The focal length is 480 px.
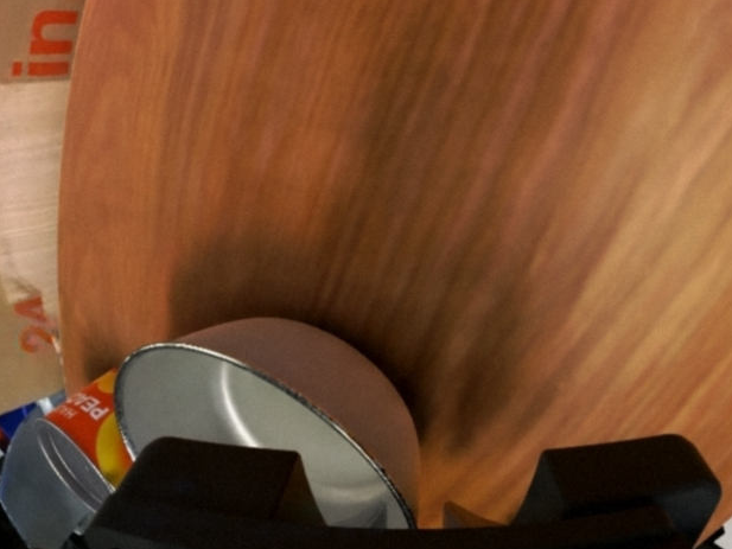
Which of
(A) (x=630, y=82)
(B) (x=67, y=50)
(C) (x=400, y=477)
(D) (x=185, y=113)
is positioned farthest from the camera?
(B) (x=67, y=50)

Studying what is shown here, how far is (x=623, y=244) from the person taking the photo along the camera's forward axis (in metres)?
0.120

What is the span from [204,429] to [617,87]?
0.202 meters

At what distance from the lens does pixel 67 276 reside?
0.228 metres

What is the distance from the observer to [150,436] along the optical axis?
0.575 feet

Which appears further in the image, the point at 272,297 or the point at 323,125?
the point at 272,297

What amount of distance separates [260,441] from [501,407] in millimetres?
111

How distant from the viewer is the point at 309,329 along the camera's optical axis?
0.156m

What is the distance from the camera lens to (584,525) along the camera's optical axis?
0.037m

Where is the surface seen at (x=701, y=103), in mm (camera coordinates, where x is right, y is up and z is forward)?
(88, 43, 97)

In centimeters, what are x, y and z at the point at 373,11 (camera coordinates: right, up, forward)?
(0.1, 7.4, 12.1)

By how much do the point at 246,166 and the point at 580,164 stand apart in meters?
0.107

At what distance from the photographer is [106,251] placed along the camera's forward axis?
20.5cm

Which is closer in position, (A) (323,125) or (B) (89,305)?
(A) (323,125)

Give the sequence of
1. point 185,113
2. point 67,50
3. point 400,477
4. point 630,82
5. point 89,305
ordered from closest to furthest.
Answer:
point 630,82 → point 400,477 → point 185,113 → point 67,50 → point 89,305

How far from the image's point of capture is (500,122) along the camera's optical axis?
0.396ft

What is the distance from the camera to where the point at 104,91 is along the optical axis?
0.171 m

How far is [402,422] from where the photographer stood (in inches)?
5.71

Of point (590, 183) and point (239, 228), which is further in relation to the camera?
point (239, 228)

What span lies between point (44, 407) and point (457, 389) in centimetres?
62.3

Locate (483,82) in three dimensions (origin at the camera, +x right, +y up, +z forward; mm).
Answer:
(31, 51, 118)

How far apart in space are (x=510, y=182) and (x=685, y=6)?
7.0 cm

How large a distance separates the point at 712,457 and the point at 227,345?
0.551ft
